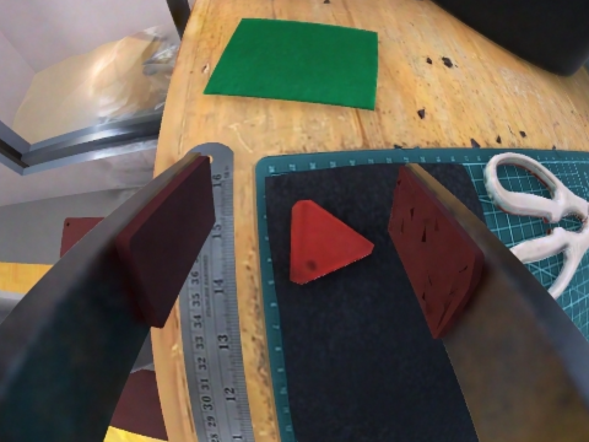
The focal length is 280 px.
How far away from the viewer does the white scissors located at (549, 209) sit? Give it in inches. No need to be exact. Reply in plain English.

The white scissors located at (549, 209) lies at roughly 5 inches from the camera.

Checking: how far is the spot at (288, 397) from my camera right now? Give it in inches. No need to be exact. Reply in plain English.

From the lens, the spot at (288, 397) is about 4 inches away.

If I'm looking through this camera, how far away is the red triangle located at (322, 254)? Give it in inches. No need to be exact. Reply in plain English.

Measured from the camera, the red triangle located at (322, 254) is 5 inches away.

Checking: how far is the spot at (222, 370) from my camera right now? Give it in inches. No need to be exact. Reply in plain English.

The z-distance from the camera to the spot at (222, 370) is 4 inches.

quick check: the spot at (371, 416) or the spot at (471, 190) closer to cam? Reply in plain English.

Weighing the spot at (371, 416) against the spot at (471, 190) for camera distance, the nearer is the spot at (371, 416).

